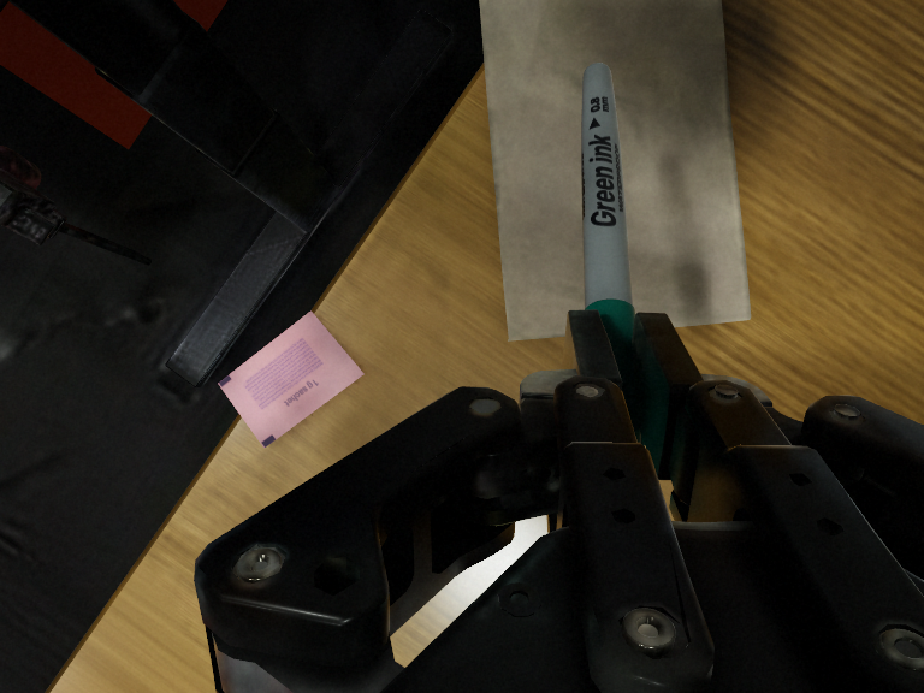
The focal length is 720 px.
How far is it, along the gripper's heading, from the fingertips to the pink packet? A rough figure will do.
about 5 inches
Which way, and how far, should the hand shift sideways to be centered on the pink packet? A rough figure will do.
left 4 inches
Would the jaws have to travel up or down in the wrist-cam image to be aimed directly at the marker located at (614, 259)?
up
